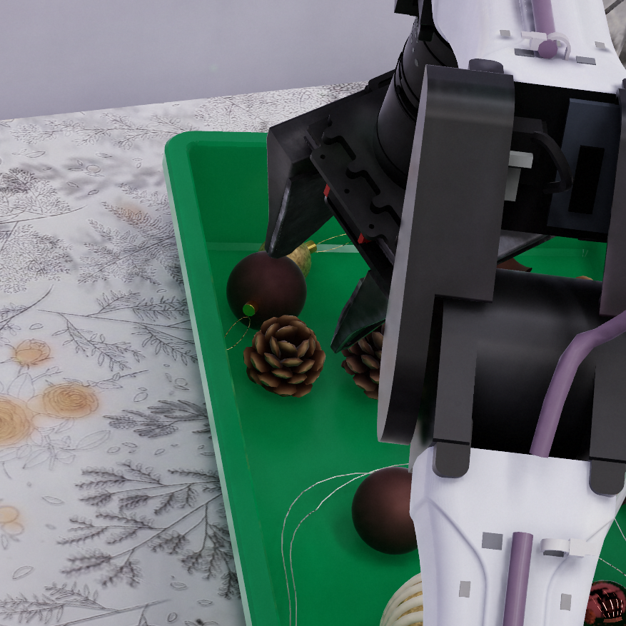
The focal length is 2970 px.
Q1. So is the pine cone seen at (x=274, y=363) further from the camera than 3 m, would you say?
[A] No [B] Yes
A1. A

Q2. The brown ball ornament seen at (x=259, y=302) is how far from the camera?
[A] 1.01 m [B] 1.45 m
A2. B

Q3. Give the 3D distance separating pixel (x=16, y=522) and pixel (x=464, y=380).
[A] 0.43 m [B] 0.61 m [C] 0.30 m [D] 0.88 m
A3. A

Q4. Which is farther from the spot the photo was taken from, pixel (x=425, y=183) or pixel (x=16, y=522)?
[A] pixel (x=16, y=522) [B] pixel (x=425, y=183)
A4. A

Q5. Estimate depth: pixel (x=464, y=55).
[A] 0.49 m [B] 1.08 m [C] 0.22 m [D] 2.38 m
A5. B

